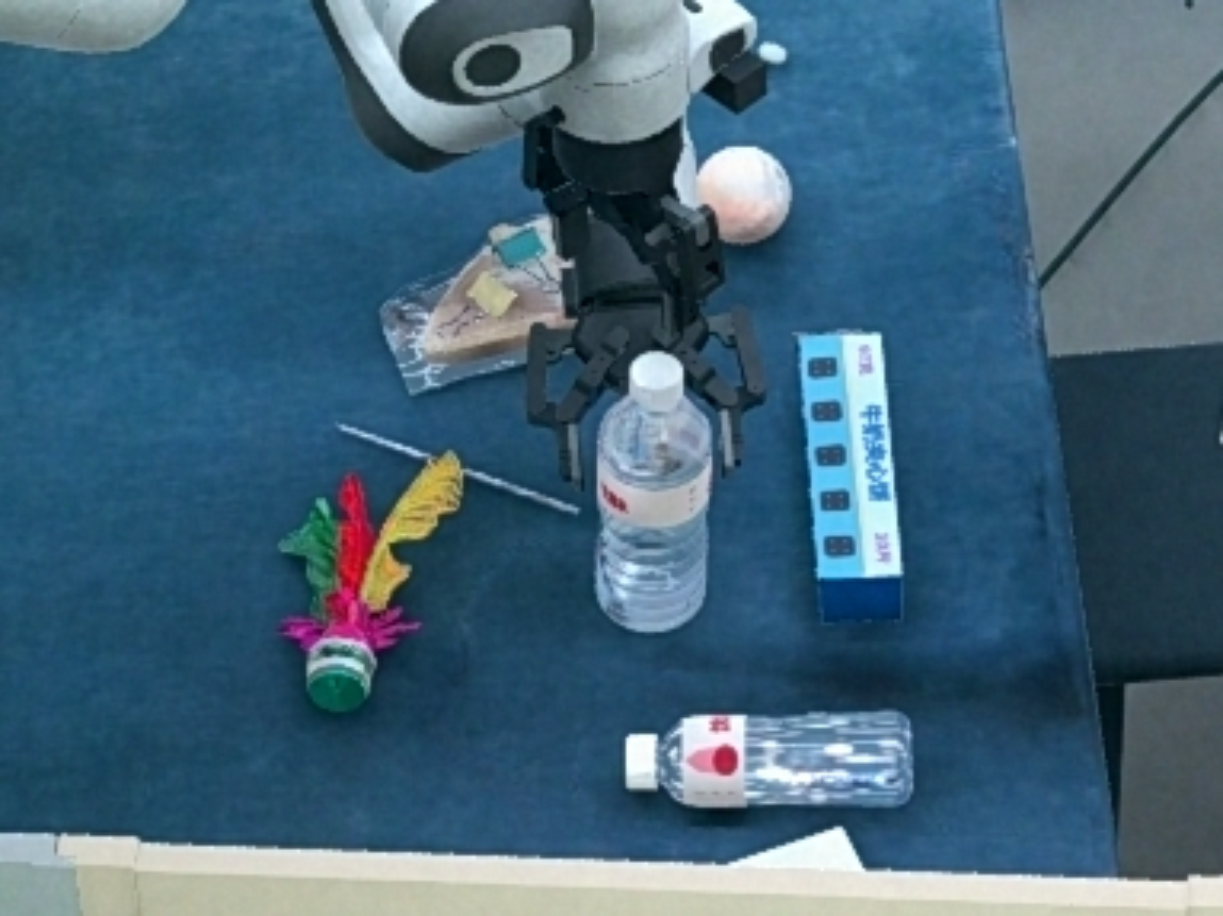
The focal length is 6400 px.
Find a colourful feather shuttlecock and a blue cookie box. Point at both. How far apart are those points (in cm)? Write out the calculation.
Colourful feather shuttlecock: pixel (346, 655), depth ≈ 389.9 cm
Blue cookie box: pixel (847, 378), depth ≈ 405.7 cm
Offset in the image plane ≈ 34.3 cm
Depth offset = 405.7 − 389.9 = 15.8 cm
Distance = √(offset in the image plane² + depth offset²) = √(34.3² + 15.8²) = 37.8 cm
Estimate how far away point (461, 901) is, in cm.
254.4
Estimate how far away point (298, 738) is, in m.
3.898
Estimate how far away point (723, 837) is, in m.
3.840
